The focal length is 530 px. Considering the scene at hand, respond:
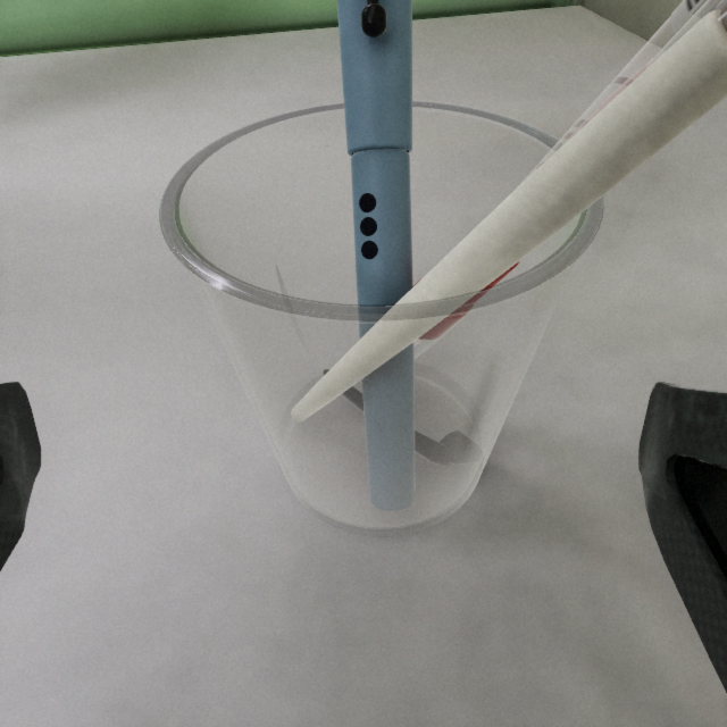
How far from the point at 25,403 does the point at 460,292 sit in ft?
0.220

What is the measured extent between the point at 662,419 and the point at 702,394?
0.40 inches

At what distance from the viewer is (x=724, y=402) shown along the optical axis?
0.203 ft

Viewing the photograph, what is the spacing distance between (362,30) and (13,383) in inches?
3.27

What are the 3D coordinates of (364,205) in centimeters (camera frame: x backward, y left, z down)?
(-10.7, 0.0, -3.2)

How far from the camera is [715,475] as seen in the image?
2.81 inches

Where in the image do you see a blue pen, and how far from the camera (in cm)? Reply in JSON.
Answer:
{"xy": [387, 260], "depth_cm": 10.8}

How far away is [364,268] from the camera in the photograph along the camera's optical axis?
0.361 ft

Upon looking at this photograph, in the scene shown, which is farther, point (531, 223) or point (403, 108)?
point (403, 108)

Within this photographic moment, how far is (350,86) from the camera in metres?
0.103

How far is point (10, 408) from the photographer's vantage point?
76 millimetres

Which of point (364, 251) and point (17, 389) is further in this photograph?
point (364, 251)

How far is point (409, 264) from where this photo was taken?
0.364 feet

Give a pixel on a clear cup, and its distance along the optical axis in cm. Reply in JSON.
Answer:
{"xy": [410, 442], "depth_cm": 9.2}

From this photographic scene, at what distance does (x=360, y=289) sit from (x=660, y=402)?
6.0 centimetres

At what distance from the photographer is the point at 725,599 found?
60 mm

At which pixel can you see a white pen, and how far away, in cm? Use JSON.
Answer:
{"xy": [566, 186], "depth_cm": 5.8}

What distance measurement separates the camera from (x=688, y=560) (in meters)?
0.067

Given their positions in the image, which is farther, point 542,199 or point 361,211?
point 361,211

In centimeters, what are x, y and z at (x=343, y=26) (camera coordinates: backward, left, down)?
(-10.2, 0.4, -6.4)
